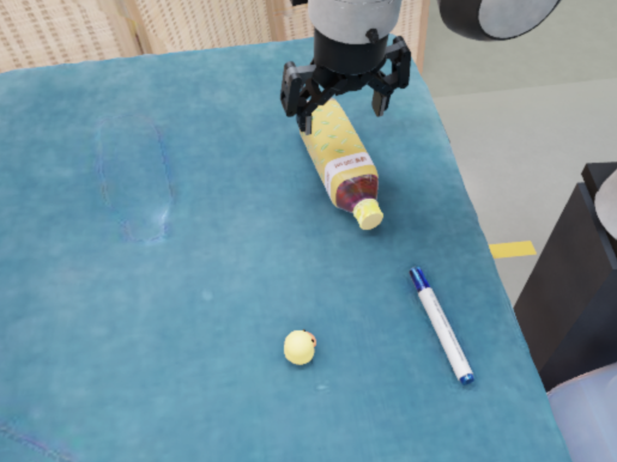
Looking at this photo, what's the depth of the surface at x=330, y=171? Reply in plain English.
About 0.715 meters from the camera.
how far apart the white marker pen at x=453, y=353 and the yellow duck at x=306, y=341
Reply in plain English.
Looks like 0.157 meters.
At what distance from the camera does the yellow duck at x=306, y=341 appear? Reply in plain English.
Somewhere near 0.598 meters.
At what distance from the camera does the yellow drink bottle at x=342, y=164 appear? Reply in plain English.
Approximately 0.713 meters.
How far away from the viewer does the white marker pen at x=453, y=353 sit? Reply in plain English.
Roughly 0.600 meters from the viewpoint.
